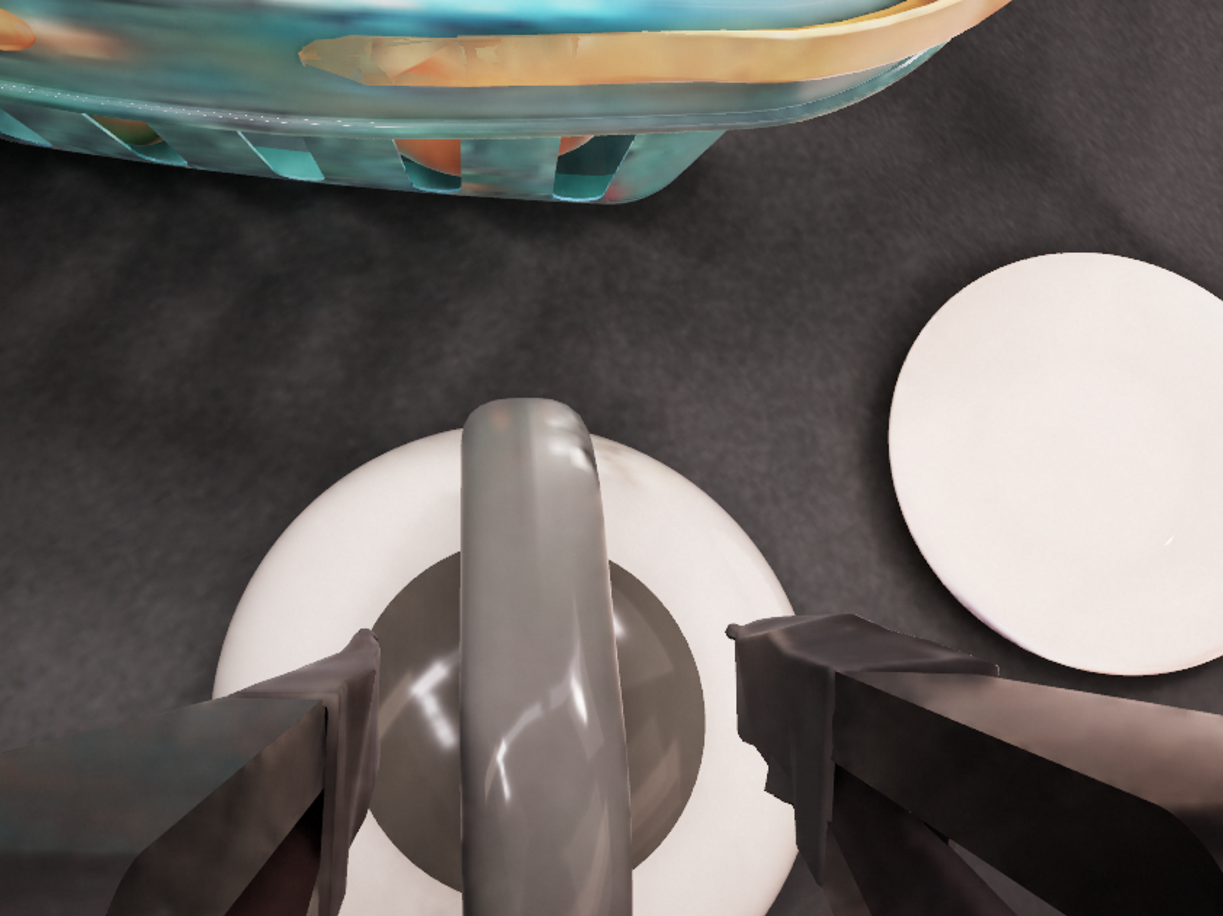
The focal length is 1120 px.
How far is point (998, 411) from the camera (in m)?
0.26
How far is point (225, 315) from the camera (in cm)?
26.7
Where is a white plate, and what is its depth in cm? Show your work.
Location: (1110, 433)
Edges: (1066, 252), (1066, 666)
Size in pixels = 666 - 252 = 414 px
True size ~ 9.6 cm
Distance = focal length * true size / size in pixels = 1120 * 9.6 / 414 = 26.0 cm
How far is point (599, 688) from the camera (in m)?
0.13
